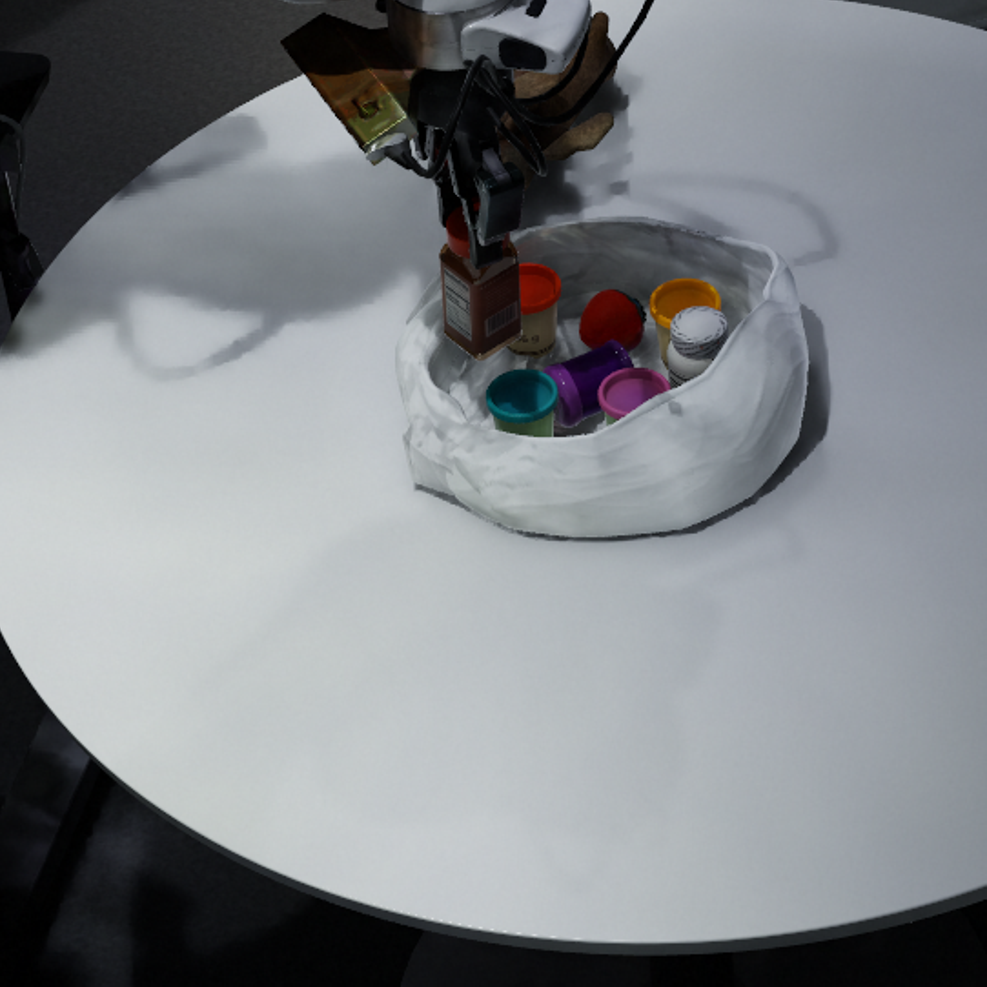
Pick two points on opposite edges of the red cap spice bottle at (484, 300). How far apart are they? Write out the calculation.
Actual span ≈ 5.5 cm
Endpoints: (442, 303), (520, 298)
Span in the image = √((520 − 442)² + (303 − 298)²) = 78 px
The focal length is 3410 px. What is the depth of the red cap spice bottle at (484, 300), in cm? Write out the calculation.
Distance from the camera = focal length × actual span / span in the image = 3410 × 5.5 / 78 = 240.4 cm
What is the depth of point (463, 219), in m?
2.364
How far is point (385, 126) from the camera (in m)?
2.177
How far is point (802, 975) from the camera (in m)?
2.937
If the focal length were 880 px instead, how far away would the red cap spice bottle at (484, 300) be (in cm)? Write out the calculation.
Distance from the camera = focal length × actual span / span in the image = 880 × 5.5 / 78 = 62.1 cm
